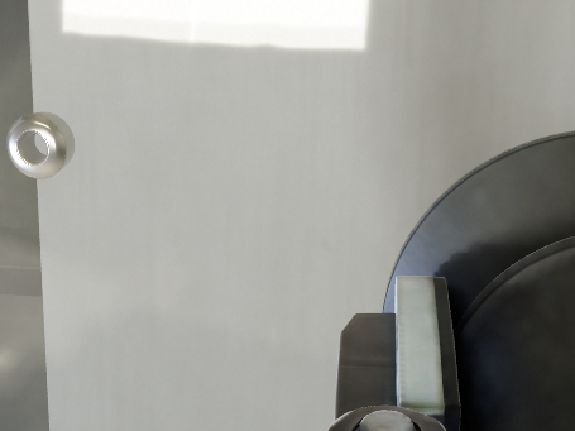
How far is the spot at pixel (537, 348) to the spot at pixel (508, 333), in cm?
Looks like 0.4 centimeters.

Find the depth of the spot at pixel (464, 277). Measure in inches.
Close to 6.4 inches.

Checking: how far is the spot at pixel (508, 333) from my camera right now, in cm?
Close to 14.7 centimeters.

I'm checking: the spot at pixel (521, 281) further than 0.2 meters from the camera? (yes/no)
no

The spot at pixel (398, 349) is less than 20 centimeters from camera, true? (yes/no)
yes

